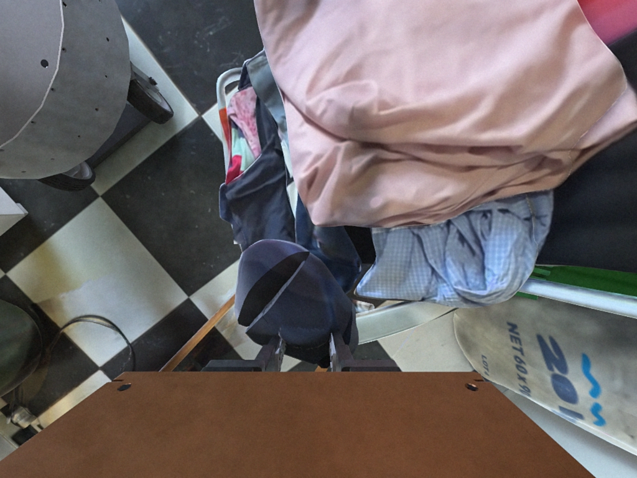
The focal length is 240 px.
For the small dark navy cloth at [308, 290] and the point at [101, 463], whose distance to the camera is larger? Tell me briefly. The small dark navy cloth at [308, 290] sits farther back.
Distance from the small dark navy cloth at [308, 290] to the point at [479, 288]? Tell me briefly. Around 22.6 centimetres.
What is the depth value of the point at [492, 274]? Tell me briefly. About 27.7 centimetres from the camera.
How far back from the lens is the point at [547, 333]? Tell me briefly. It's about 57.4 centimetres away.
Is it the point at [352, 426] or the point at [611, 193] that's farther from the camera? Tell me briefly. That's the point at [611, 193].
